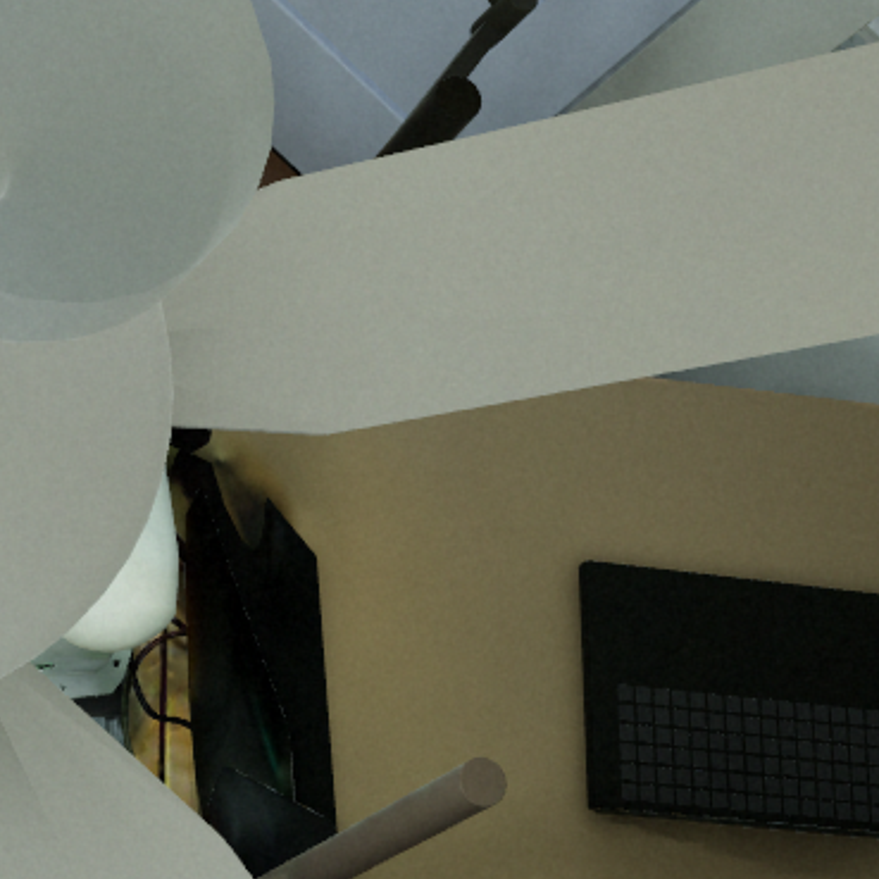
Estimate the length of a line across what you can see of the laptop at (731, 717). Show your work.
True size ≈ 24.4 cm
Edge pixels: (722, 823), (744, 578)
Apparent size = √((744 − 722)² + (823 − 578)²) = 246 px
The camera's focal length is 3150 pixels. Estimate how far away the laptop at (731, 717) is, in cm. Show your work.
Depth = focal length × true size ÷ apparent size = 3150 × 24.4 ÷ 246 = 312.4 cm
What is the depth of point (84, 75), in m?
0.940
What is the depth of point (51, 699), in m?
1.154
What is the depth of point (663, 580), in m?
2.977
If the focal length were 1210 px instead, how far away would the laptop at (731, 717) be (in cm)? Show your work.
Depth = focal length × true size ÷ apparent size = 1210 × 24.4 ÷ 246 = 120.0 cm
